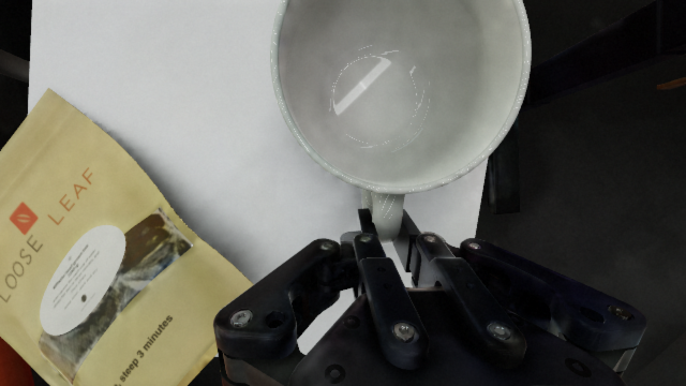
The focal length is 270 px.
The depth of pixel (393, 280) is 3 inches.
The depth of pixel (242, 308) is 3 inches.
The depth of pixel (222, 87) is 8 inches.
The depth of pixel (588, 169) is 34 inches.
